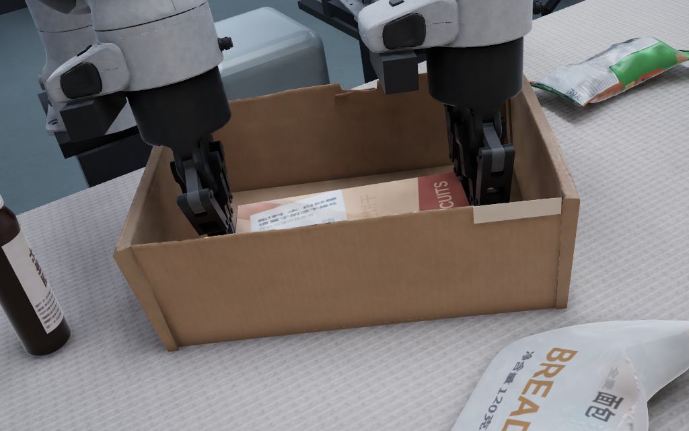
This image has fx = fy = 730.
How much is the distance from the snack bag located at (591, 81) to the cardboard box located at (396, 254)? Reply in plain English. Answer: About 419 millimetres apart.
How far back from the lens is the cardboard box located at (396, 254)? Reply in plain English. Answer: It's about 570 millimetres away.
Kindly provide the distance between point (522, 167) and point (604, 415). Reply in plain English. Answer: Somewhere around 331 millimetres.
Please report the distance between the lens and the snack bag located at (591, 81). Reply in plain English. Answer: Roughly 851 millimetres.
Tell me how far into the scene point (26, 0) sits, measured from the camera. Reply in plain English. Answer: Approximately 898 millimetres.
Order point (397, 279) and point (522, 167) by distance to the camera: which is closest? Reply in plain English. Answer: The closer one is point (397, 279).
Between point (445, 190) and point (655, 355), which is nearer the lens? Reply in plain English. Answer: point (655, 355)
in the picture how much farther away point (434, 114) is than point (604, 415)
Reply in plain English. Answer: Point (434, 114) is 335 millimetres farther back.
